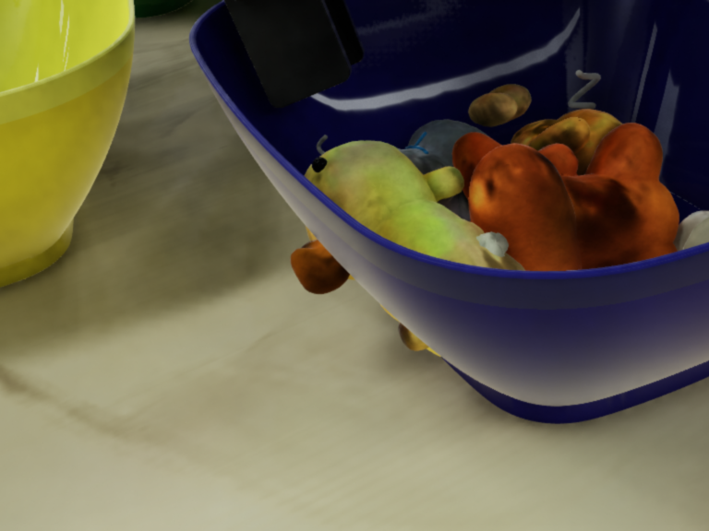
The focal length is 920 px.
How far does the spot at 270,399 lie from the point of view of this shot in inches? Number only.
10.3
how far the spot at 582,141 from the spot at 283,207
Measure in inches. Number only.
4.7
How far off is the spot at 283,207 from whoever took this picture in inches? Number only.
13.7
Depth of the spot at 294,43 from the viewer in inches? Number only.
8.9
